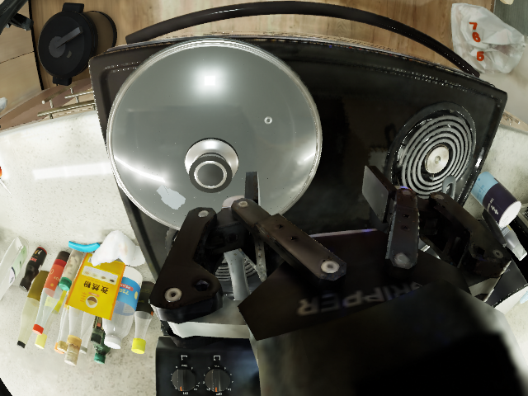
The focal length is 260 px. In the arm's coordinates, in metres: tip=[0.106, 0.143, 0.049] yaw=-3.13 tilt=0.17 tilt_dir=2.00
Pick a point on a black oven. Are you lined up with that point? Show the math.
Black oven: at (205, 16)
Spot straight below the gripper: (281, 113)
Error right in the image ≈ -0.087 m
Error up in the image ≈ 0.118 m
Image right, in the arm's axes = (cos(yaw), sin(yaw)) = (cos(-3.13), sin(-3.13)) = (-1.000, -0.012)
Image up, in the arm's axes = (-sin(yaw), cos(yaw)) = (0.012, -1.000)
Move = error right × image right + error up × image up = -0.087 × (-1.000, -0.012) + 0.118 × (0.012, -1.000) = (0.088, -0.117) m
Goal = tip + move = (0.106, 0.143) + (0.088, -0.117) = (0.194, 0.026) m
Distance to move = √(0.088² + (-0.117)²) = 0.146 m
Lined up (within 0.02 m)? 0.146 ≥ 0.02, so no
